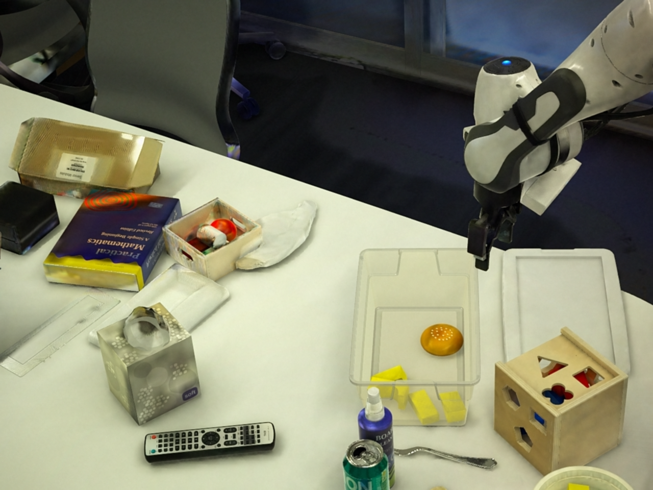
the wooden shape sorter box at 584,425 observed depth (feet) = 6.3
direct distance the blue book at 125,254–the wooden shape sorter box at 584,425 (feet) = 3.0
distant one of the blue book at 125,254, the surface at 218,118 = surface at 218,118
